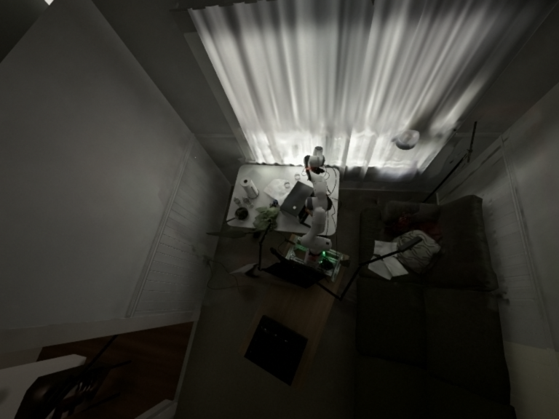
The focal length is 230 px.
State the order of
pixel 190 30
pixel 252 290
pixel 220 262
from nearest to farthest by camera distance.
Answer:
pixel 190 30 → pixel 252 290 → pixel 220 262

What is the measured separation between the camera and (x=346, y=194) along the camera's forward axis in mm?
3217

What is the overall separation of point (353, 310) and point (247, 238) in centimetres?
161.9

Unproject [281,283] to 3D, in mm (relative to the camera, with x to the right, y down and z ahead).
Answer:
(17, 703, 2156)

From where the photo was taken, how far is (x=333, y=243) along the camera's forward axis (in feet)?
9.809

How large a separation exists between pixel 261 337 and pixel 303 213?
119.1cm

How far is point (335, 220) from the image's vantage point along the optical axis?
7.655 ft

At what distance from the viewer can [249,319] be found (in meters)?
2.808

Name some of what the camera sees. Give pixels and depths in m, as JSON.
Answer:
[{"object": "green cloth", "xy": [261, 217], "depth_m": 2.415}]

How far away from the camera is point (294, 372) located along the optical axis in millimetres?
1825

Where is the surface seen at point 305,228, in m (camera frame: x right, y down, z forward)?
(0.269, 0.193, 2.358)

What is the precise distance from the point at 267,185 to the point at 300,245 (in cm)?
80.7

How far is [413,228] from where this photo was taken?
94.56 inches

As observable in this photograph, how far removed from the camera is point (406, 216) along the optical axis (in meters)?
2.278

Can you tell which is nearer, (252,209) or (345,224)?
(252,209)

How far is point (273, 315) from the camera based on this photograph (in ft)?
6.852

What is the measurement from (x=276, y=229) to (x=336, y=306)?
4.015 ft

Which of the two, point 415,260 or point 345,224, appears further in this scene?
point 345,224
